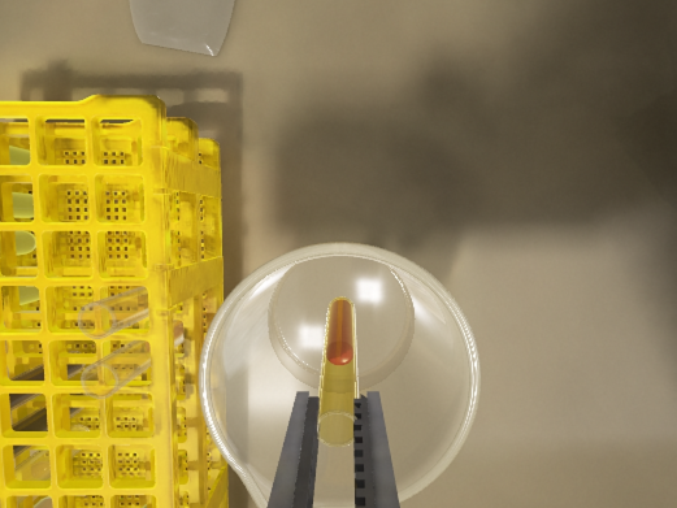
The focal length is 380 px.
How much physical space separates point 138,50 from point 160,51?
11mm

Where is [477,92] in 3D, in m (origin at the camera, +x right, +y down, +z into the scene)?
(0.073, -0.084, 0.195)

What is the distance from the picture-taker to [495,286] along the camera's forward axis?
203 mm

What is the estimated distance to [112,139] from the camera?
0.195 metres

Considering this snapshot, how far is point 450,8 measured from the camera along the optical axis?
191 millimetres

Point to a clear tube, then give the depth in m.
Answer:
[105,320], 0.137 m

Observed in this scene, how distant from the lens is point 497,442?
0.690ft

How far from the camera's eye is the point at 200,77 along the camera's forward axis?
196 mm

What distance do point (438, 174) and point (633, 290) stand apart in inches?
4.92

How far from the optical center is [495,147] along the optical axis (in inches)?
7.75

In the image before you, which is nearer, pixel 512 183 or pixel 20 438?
pixel 20 438

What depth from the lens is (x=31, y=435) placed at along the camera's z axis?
0.482ft

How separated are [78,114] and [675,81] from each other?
0.278 meters

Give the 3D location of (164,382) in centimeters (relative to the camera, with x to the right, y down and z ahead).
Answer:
(-6.5, 4.8, 14.3)

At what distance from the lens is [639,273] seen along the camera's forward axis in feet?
0.660

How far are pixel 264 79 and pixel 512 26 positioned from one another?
5.16 inches

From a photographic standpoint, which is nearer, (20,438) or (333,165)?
(20,438)

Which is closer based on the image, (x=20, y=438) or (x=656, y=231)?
(x=20, y=438)
